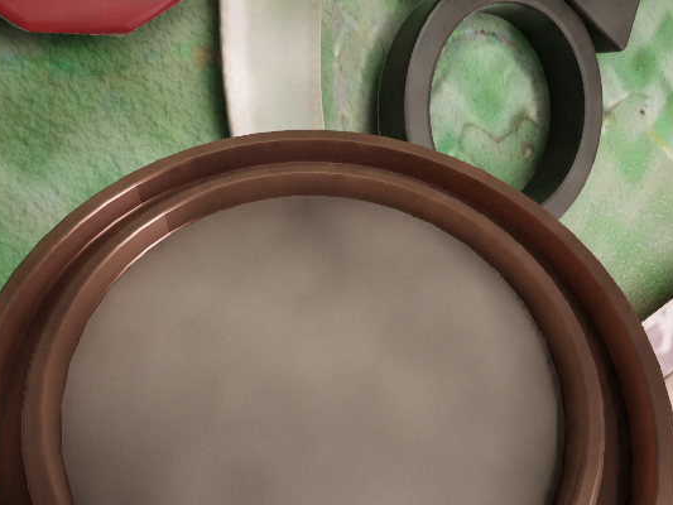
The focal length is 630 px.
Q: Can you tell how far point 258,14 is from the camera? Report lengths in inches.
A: ~8.6 in.
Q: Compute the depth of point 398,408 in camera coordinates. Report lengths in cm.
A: ~6.8 cm.
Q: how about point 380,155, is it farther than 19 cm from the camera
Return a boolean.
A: False
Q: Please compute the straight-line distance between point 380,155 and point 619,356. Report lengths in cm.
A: ~4.1 cm.
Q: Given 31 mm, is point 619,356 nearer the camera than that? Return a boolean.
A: False
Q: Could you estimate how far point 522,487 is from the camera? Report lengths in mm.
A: ~64 mm.
